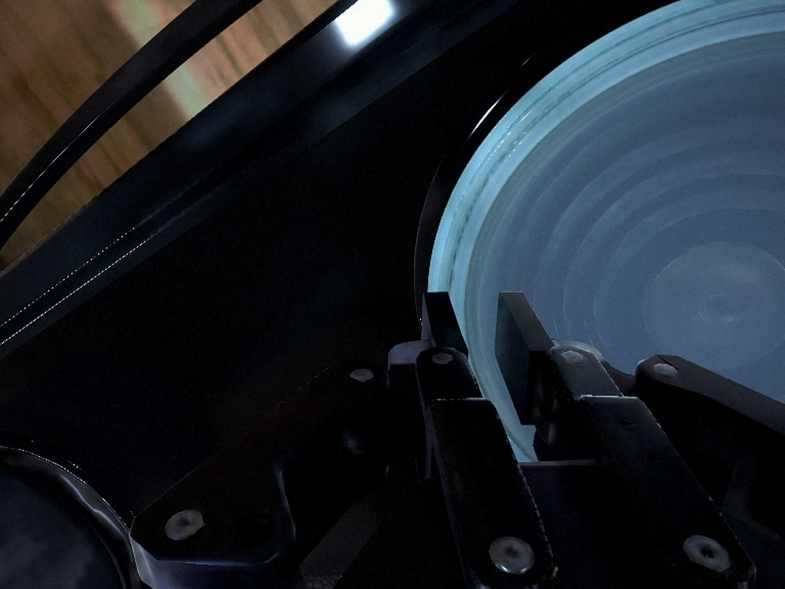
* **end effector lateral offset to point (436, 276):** 0.4 centimetres left
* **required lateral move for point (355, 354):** left
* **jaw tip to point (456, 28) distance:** 11.3 centimetres
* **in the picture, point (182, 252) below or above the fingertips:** above
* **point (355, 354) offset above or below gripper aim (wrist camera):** 6.0 centimetres down
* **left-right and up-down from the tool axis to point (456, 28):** 0.3 centimetres right; 8.2 centimetres up
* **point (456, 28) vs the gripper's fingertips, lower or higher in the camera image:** higher
